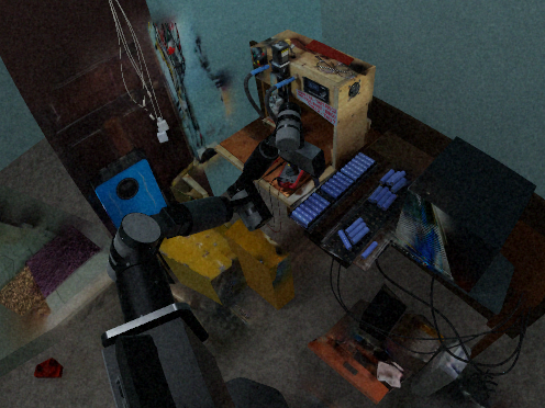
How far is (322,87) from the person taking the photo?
1150mm

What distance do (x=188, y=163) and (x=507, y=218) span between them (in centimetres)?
150.9

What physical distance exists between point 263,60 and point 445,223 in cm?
80.0

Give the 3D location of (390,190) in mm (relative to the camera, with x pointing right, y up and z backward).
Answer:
(404, 49, -1274)

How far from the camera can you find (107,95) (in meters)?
1.453

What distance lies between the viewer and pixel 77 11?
3.871 ft

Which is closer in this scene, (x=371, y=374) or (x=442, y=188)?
(x=442, y=188)

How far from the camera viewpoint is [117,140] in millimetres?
1591

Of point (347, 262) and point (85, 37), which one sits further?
point (85, 37)

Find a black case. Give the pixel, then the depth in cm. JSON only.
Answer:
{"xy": [485, 206], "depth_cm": 92.9}

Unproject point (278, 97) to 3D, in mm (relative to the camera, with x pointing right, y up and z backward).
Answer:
(20, 376, -1314)

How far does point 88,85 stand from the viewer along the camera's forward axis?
1370mm

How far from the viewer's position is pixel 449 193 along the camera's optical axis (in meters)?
0.968

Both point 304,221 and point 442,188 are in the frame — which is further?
point 304,221

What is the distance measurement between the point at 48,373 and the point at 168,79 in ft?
5.335

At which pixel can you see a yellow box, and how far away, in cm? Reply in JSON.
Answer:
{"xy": [271, 282], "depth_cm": 159.4}

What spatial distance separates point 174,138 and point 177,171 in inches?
7.46

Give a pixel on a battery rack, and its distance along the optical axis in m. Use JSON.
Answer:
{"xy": [334, 205], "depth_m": 1.247}

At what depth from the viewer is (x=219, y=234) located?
5.830 ft

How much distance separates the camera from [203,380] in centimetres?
56.5
